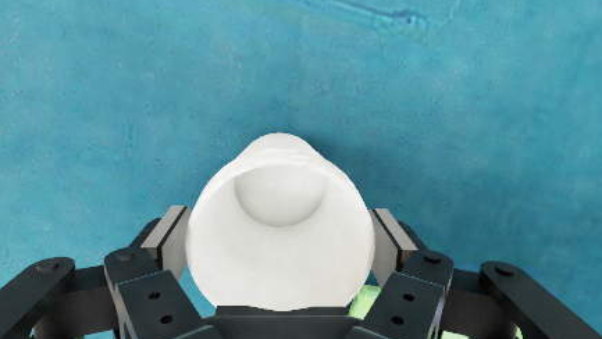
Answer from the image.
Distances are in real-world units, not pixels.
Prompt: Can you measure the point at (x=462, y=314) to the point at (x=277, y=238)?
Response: 11.5 centimeters

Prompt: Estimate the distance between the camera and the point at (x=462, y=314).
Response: 10.5 centimeters

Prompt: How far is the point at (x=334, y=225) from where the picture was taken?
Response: 18.5 centimeters

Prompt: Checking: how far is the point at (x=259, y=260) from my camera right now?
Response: 18.2 centimeters

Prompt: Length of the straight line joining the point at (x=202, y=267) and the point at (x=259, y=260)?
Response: 4.5 centimeters

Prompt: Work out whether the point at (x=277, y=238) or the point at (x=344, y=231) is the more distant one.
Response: The point at (x=277, y=238)

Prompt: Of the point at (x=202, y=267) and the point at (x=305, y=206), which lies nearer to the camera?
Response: The point at (x=202, y=267)

